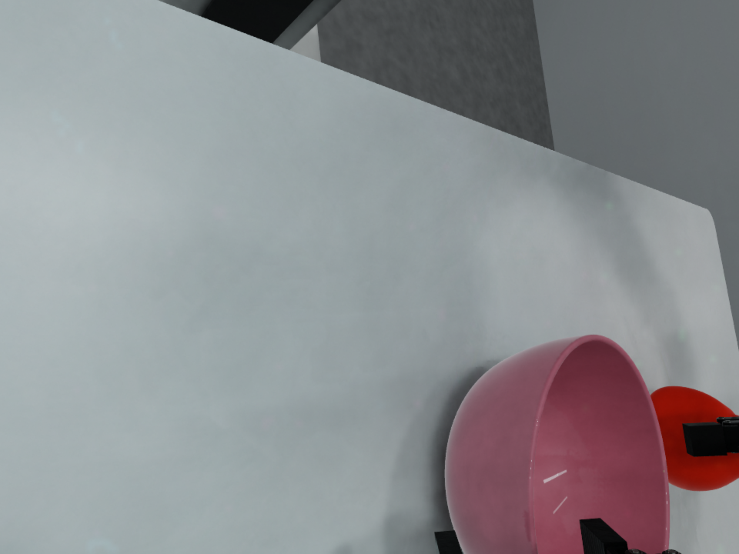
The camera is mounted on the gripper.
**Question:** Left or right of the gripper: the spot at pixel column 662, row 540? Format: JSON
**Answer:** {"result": "right"}

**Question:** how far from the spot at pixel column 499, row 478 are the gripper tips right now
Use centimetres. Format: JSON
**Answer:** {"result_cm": 2.7}

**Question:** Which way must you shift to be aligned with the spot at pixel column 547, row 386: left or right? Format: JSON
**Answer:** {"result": "right"}

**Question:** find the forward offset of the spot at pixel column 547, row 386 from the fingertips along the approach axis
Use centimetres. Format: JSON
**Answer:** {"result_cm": 1.9}

